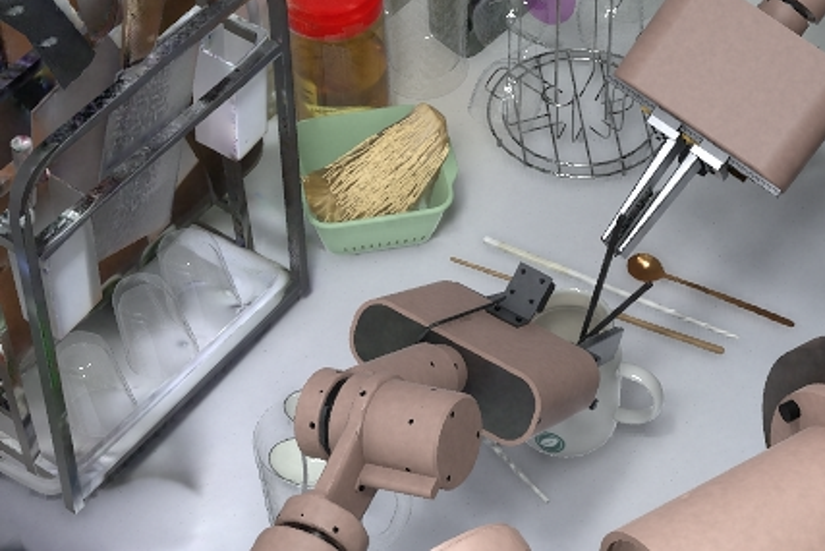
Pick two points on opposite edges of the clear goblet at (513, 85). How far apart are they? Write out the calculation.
True size ≈ 9.8 cm
Endpoints: (492, 129), (542, 25)
Apparent size = √((542 - 492)² + (129 - 25)²) = 115 px
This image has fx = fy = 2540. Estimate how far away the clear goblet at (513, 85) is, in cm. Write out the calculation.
Distance = focal length × true size / apparent size = 2540 × 9.8 / 115 = 216.5 cm
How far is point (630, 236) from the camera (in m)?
1.775
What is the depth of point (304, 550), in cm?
148.4
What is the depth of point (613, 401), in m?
1.900
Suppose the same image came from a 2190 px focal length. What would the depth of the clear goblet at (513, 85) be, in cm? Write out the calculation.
Distance = focal length × true size / apparent size = 2190 × 9.8 / 115 = 186.6 cm
